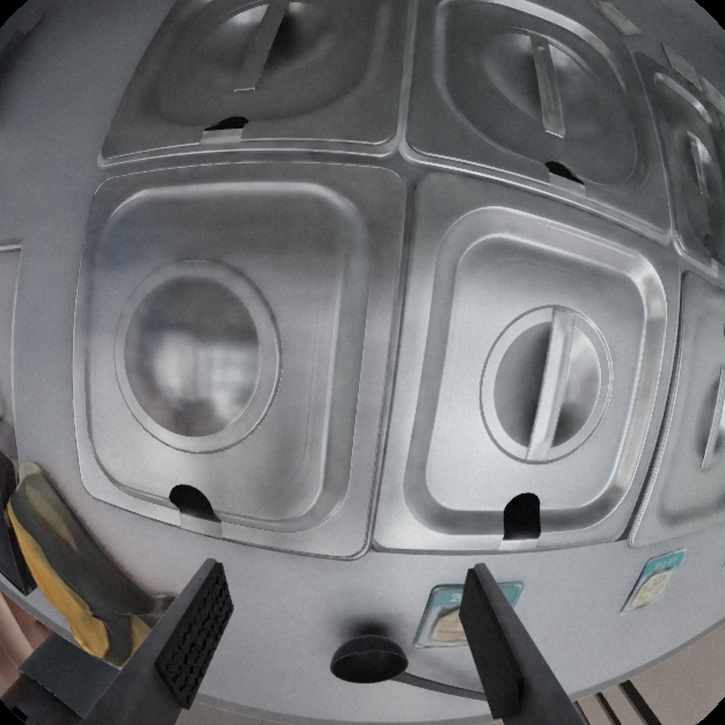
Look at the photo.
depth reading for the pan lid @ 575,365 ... 149mm
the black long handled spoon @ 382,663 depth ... 139mm
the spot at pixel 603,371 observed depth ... 144mm
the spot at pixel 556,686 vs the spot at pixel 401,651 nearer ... the spot at pixel 556,686
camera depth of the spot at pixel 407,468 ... 139mm
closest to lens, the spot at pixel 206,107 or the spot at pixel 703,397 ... the spot at pixel 206,107
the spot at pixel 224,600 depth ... 92mm
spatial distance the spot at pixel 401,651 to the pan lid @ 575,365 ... 170mm
